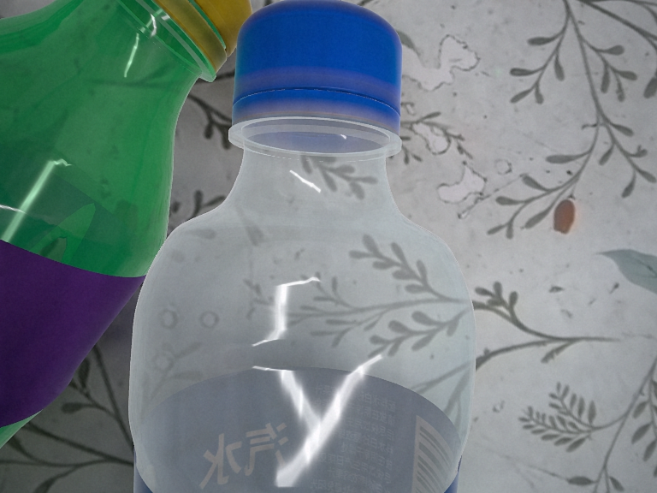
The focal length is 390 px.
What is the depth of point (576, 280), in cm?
12.5
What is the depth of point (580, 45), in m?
0.123
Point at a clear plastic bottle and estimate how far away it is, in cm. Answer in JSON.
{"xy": [328, 384], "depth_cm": 4.5}
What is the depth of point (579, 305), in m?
0.125
